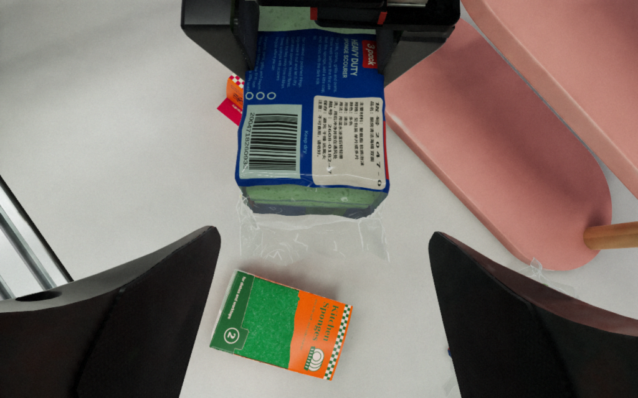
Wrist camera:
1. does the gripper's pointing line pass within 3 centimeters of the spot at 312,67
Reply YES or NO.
YES
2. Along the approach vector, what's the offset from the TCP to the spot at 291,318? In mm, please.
35 millimeters.
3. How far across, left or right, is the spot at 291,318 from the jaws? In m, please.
About 0.028 meters to the left.
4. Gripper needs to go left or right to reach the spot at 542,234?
For the spot at 542,234, it's right.
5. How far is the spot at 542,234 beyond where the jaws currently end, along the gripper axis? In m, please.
The spot at 542,234: 0.168 meters.
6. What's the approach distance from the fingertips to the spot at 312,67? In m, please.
Around 0.091 meters forward.
